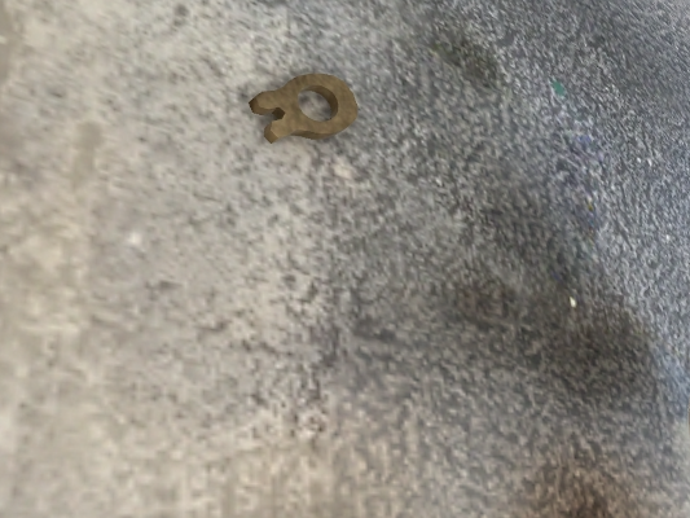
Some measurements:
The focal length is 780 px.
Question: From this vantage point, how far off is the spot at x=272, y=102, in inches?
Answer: 11.6 in

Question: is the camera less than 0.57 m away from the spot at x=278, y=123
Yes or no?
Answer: yes

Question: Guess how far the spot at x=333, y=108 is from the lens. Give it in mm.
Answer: 321 mm

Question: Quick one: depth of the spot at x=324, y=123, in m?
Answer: 0.310 m

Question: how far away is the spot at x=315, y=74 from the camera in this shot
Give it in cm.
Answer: 31.6 cm

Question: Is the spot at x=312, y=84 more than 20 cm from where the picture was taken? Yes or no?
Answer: yes

